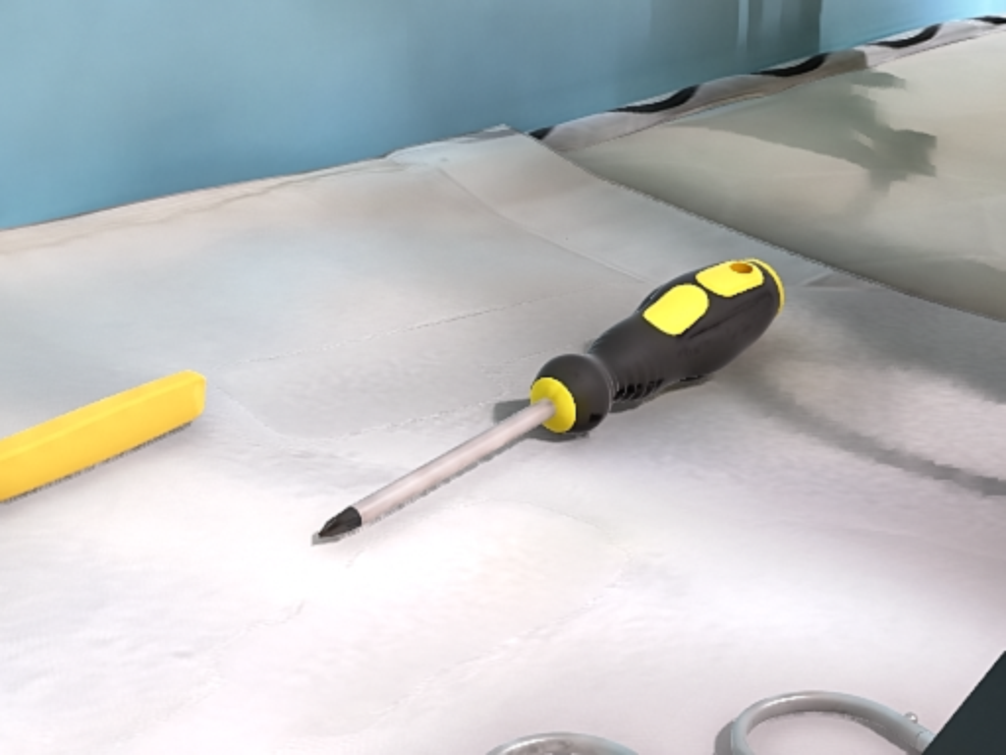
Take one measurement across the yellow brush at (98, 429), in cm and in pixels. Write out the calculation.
Real span: about 1.6 cm
Edge pixels: (89, 405), (110, 458)
Apparent span = sqrt((110 - 89)^2 + (458 - 405)^2) = 57 px
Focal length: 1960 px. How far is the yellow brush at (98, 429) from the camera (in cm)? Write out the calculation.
Distance = focal length * real span / apparent span = 1960 * 1.6 / 57 = 55.0 cm
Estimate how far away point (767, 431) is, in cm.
60.0
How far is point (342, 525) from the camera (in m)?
0.524
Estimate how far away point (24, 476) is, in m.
0.521
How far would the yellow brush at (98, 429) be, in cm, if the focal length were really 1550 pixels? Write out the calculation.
Distance = focal length * real span / apparent span = 1550 * 1.6 / 57 = 43.5 cm
